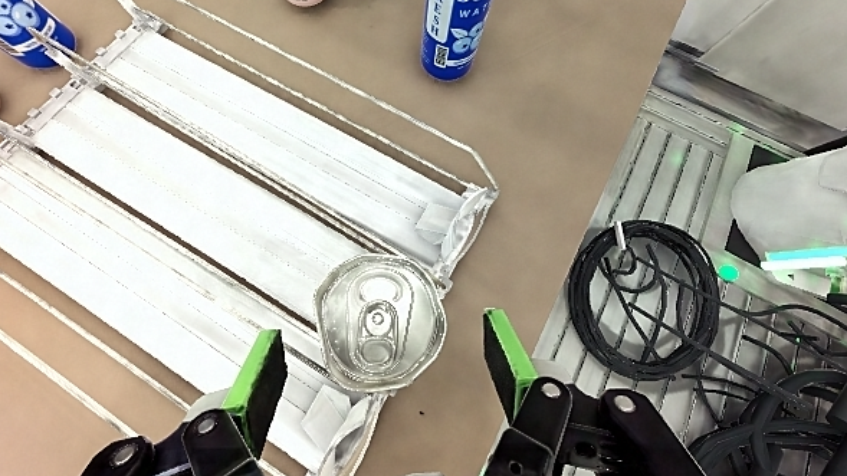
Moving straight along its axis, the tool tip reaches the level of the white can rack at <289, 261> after 4.4 inches.
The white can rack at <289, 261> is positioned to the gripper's left.
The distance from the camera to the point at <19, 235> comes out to 10.5 inches.
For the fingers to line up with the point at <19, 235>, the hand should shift 11.1 inches to the left.
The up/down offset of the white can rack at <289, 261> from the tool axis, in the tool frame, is 1.1 inches down.
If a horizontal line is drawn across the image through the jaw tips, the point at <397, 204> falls above it.
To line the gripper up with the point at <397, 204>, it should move 0.5 inches to the right and 0.4 inches up.
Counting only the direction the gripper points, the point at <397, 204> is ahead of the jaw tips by 5.3 inches.
